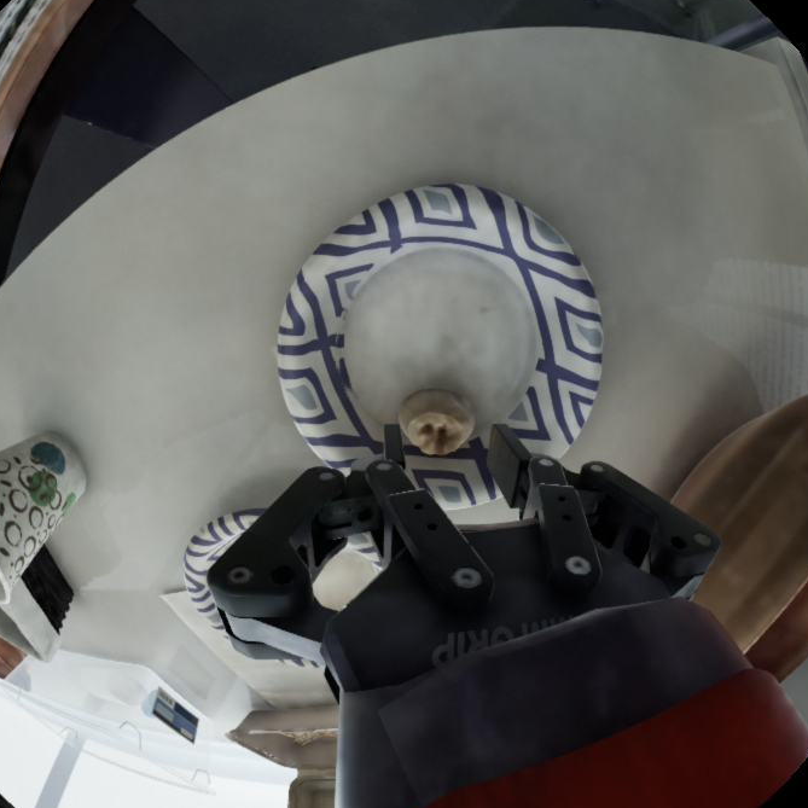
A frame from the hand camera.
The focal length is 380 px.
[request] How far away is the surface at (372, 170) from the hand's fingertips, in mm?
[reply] Distance is 136mm.
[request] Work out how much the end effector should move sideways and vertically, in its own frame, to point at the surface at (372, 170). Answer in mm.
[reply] The gripper should go 32mm left and 127mm up.
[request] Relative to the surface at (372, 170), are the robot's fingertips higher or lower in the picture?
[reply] The robot's fingertips are lower in the picture.
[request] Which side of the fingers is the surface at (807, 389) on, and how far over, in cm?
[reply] Best guess: 37.7cm right.
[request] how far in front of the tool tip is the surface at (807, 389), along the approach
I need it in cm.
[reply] It's 3.0cm.
